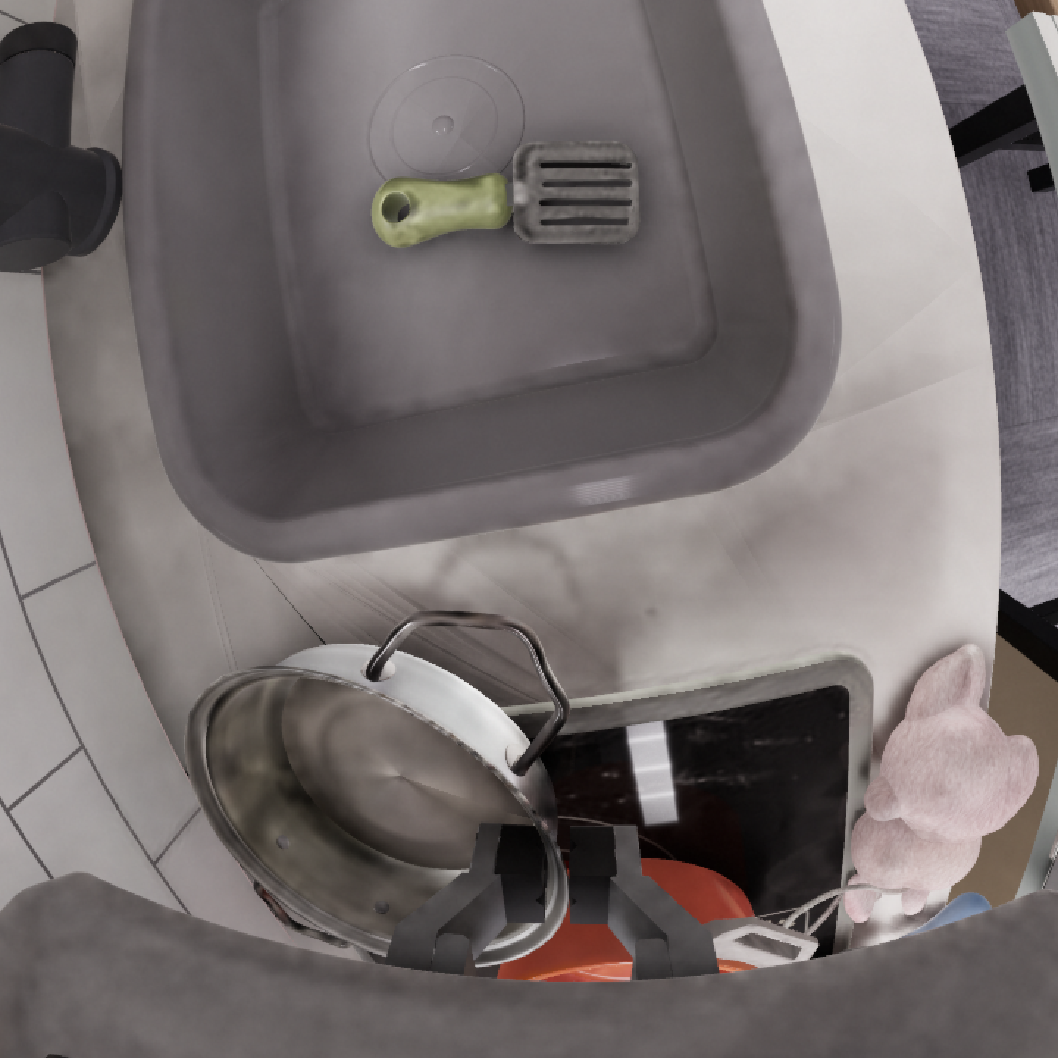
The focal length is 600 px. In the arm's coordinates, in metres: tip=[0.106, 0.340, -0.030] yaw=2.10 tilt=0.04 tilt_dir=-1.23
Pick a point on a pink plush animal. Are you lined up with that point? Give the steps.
Pink plush animal: at (929, 767)
Spot straight below the gripper: (566, 765)
Error right in the picture ≈ 0.095 m
Error up in the picture ≈ 0.006 m
Picture right, in the arm's axes = (cos(yaw), sin(yaw)) = (cos(2.10), sin(2.10)) = (-0.505, 0.863)
Picture up, in the arm's axes = (-sin(yaw), cos(yaw)) = (-0.863, -0.505)
Move = error right · picture right + error up · picture up = 0.095 · (-0.505, 0.863) + 0.006 · (-0.863, -0.505) = (-0.053, 0.079) m
New position = tip + move = (0.106, 0.340) + (-0.053, 0.079) = (0.053, 0.419) m
Length of the move = √((-0.053)² + 0.079²) = 0.095 m
Lined up (within 0.02 m)? 0.095 ≥ 0.02, so no
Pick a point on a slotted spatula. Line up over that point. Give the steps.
Slotted spatula: at (484, 210)
Spot straight below the gripper: (566, 765)
Error right in the picture ≈ -0.028 m
Error up in the picture ≈ 0.151 m
Picture right, in the arm's axes = (cos(yaw), sin(yaw)) = (cos(2.10), sin(2.10)) = (-0.505, 0.863)
Picture up, in the arm's axes = (-sin(yaw), cos(yaw)) = (-0.863, -0.505)
Move = error right · picture right + error up · picture up = -0.028 · (-0.505, 0.863) + 0.151 · (-0.863, -0.505) = (-0.116, -0.100) m
New position = tip + move = (0.106, 0.340) + (-0.116, -0.100) = (-0.010, 0.240) m
Length of the move = √((-0.116)² + (-0.100)²) = 0.153 m
Lined up before the move (within 0.02 m)? 0.153 ≥ 0.02, so no
